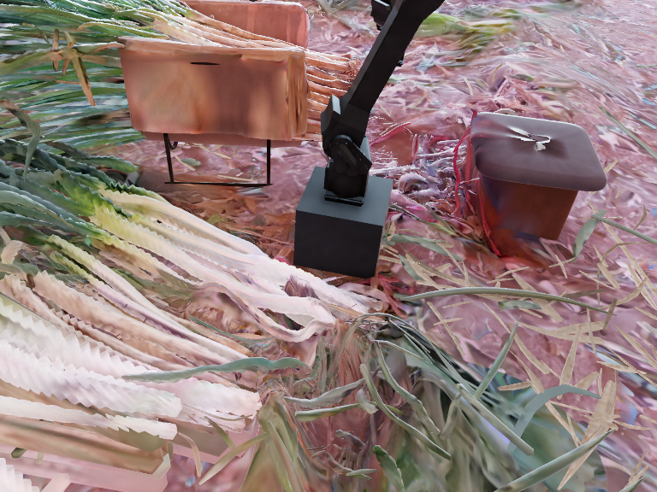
Input: depth from camera for the large leek near (111, 397)
(Unit: mm) Format: JSON
Output: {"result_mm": 609}
Input: How far off is the brown tapered box near (526, 166) from whoever took this picture? (Unit: mm) Format: JSON
Output: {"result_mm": 965}
Input: In this picture, how far from the camera is the pale plant stalk near (183, 348)? (Unit: mm) Format: JSON
Output: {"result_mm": 755}
Input: Which is closer: pixel (206, 111), pixel (206, 368)? Format: JSON
Output: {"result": "pixel (206, 368)"}
Input: Is pixel (198, 460) set back farther from the camera than pixel (256, 314)? Format: JSON
Output: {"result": false}
Input: Does pixel (351, 62) lie farther from the camera than pixel (264, 470)? Format: JSON
Output: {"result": true}
Input: depth from camera for pixel (554, 471)
(Unit: mm) Format: JSON
Output: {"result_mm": 661}
